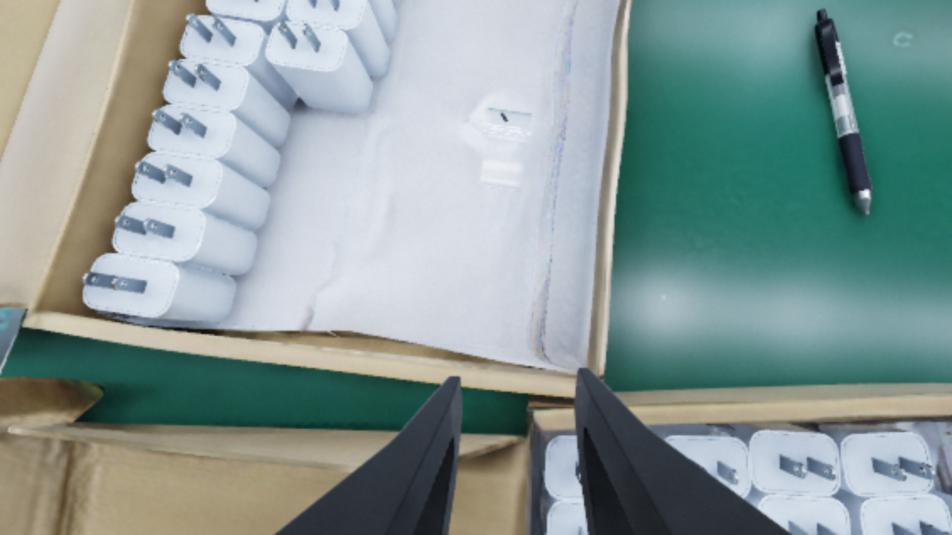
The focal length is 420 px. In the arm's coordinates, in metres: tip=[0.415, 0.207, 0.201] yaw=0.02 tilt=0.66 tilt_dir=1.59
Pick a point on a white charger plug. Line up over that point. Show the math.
White charger plug: pixel (302, 61)
Spot straight below the gripper: (515, 365)
Offset right in the image ≈ -0.117 m
Offset up in the image ≈ 0.157 m
Image right, in the arm's axes = (cos(yaw), sin(yaw)) = (cos(0.02), sin(0.02)) = (1.000, 0.020)
Image up, in the arm's axes = (-sin(yaw), cos(yaw)) = (-0.020, 1.000)
Move = offset right * image right + offset up * image up = -0.117 * (1.000, 0.020) + 0.157 * (-0.020, 1.000) = (-0.120, 0.155) m
Target = tip + move = (0.415, 0.207) + (-0.120, 0.155) = (0.295, 0.362) m
Distance to move = sqrt((-0.120)^2 + 0.155^2) = 0.196 m
Lined up before the move (within 0.02 m)? 0.196 >= 0.02, so no
